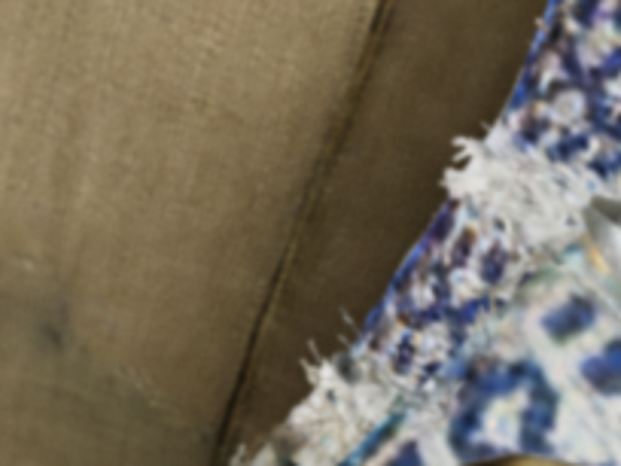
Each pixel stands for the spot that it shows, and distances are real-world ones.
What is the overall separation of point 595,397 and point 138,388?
351mm

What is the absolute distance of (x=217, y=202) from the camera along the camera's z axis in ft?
1.411

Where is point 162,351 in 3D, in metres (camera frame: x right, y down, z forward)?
(-0.090, 0.078, 0.457)

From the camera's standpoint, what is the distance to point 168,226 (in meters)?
0.437

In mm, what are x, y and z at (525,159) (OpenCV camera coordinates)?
(98, -33, 293)

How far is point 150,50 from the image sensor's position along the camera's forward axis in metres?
0.414

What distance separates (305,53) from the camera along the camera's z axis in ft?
1.334

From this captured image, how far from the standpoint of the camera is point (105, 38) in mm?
415

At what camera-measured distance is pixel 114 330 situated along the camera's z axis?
0.459 meters

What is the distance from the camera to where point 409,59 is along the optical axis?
0.388 metres

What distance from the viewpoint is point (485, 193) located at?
0.299 meters

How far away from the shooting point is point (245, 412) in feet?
1.487

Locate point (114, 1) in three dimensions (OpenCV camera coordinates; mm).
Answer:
(-99, -123, 411)
